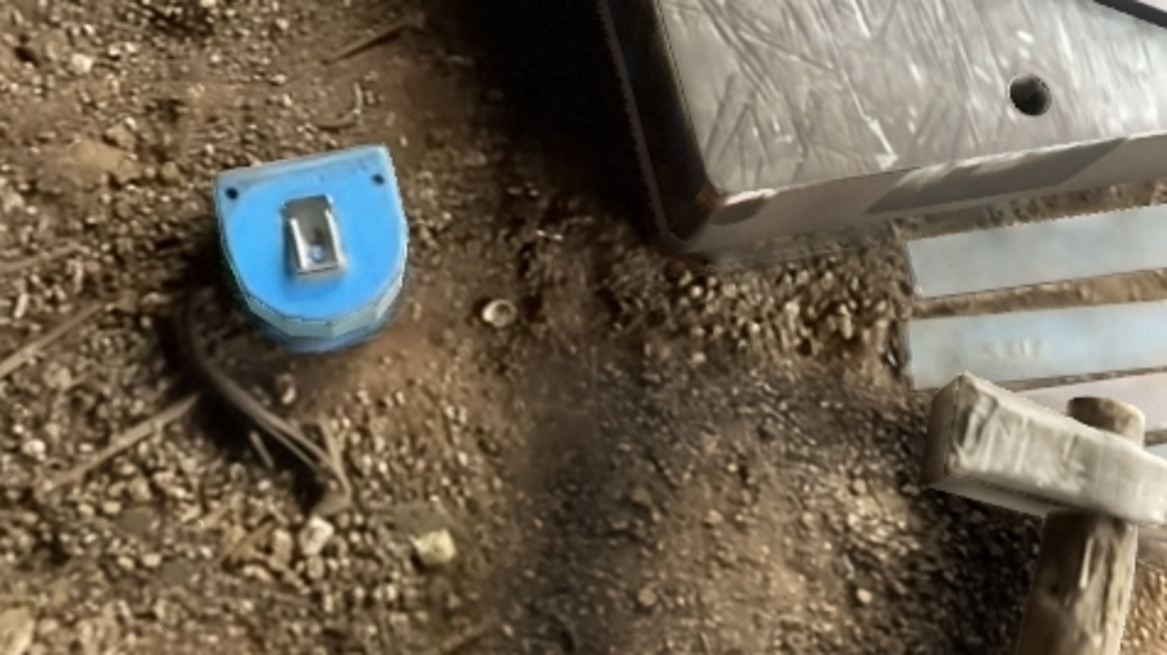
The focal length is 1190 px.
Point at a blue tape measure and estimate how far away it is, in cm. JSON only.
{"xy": [312, 268], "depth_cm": 39.5}
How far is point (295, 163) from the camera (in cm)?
40.8
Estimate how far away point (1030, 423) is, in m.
0.421
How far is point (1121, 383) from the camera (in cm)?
46.8
